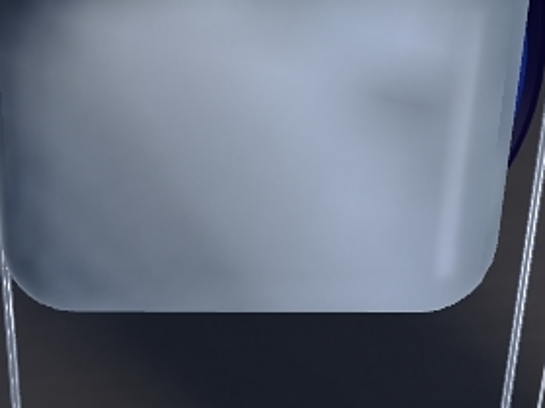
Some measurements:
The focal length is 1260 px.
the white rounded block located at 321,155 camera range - 15 centimetres
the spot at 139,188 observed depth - 15 centimetres
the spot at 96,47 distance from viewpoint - 14 centimetres
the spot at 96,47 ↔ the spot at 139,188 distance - 2 centimetres
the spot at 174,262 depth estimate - 16 centimetres
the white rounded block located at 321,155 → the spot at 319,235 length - 1 centimetre
